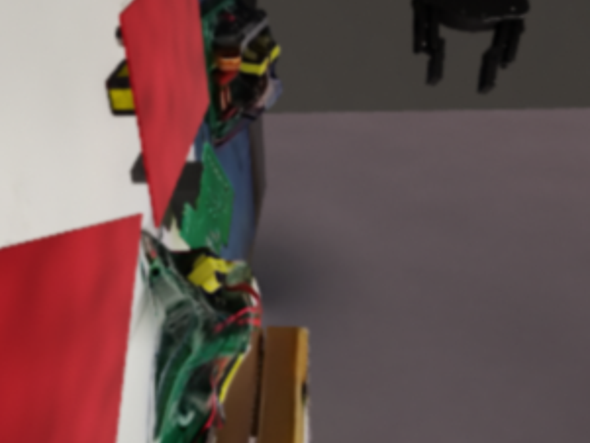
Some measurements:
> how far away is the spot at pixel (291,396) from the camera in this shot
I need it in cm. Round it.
approx. 62cm
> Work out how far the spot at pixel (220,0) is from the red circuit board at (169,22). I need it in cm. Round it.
approx. 45cm
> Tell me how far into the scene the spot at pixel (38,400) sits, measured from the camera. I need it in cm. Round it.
approx. 23cm
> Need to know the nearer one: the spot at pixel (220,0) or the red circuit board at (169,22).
the red circuit board at (169,22)
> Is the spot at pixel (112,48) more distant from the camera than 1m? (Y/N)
N
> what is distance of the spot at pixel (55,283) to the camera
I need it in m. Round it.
approx. 0.23m
